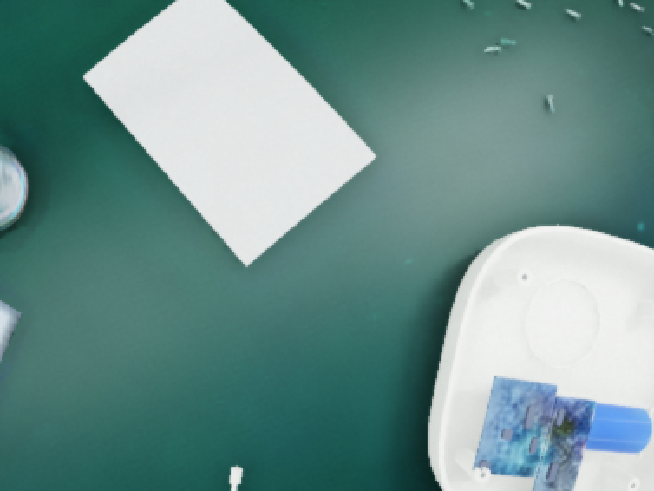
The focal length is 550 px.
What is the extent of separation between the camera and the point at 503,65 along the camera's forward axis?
8.00 inches

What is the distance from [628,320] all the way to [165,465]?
0.628 feet

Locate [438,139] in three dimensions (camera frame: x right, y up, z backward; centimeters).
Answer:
(4.1, 4.0, -19.9)

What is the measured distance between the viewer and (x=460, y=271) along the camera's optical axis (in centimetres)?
19.7

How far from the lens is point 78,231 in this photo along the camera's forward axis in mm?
185

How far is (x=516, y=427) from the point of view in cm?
17.3

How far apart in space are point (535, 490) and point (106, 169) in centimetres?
19.4

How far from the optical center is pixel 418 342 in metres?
0.194

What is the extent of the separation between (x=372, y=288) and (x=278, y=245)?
0.037 meters

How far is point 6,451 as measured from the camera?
0.177m

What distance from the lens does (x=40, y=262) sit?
0.183 m

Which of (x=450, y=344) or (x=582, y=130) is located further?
(x=582, y=130)

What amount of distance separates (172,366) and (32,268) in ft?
0.215

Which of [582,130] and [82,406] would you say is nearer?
[82,406]

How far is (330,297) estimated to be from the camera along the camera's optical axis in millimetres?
192

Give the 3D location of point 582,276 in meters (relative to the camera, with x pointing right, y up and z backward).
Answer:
(0.100, -0.010, -0.198)
